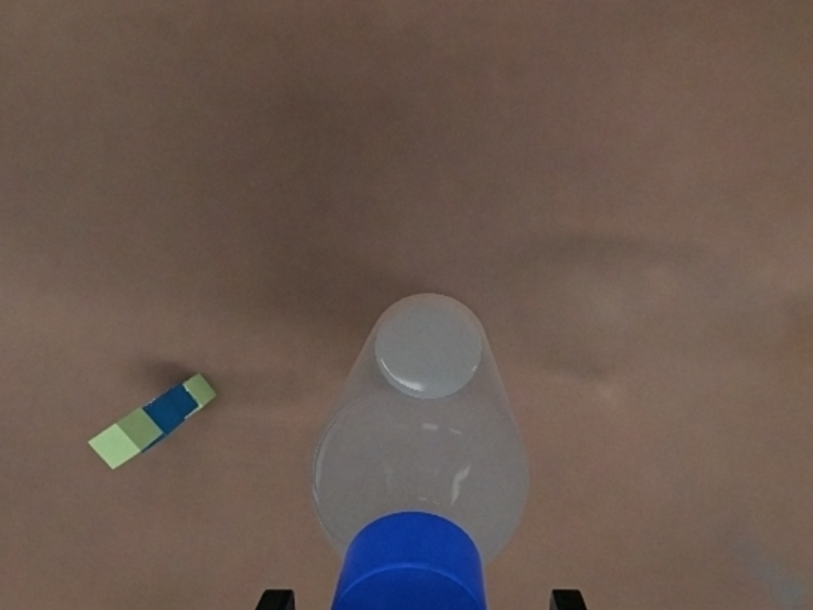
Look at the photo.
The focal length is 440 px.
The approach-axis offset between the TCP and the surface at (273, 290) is 195 mm.
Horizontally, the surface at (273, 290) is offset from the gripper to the left.
